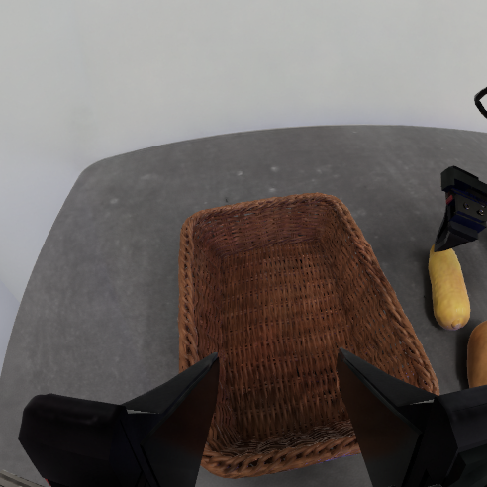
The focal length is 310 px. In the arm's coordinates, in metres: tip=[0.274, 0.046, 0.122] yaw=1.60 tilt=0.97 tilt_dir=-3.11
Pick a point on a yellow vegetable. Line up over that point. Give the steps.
Yellow vegetable: pixel (447, 290)
Spot straight below the gripper: (283, 430)
Gap right in the picture ≈ 0.183 m
Gap up in the picture ≈ 0.119 m
Picture right, in the arm's axes = (cos(yaw), sin(yaw)) = (cos(1.60), sin(1.60)) = (-0.029, 1.000)
Picture up, in the arm's axes = (-sin(yaw), cos(yaw)) = (-1.000, -0.029)
Move = gap right × picture right + gap up × picture up = 0.183 × (-0.029, 1.000) + 0.119 × (-1.000, -0.029) = (-0.124, 0.180) m
Target = tip + move = (0.274, 0.046) + (-0.124, 0.180) = (0.150, 0.226) m
Distance to move = √((-0.124)² + 0.180²) = 0.219 m
Lined up before moving (within 0.02 m)? 0.219 ≥ 0.02, so no
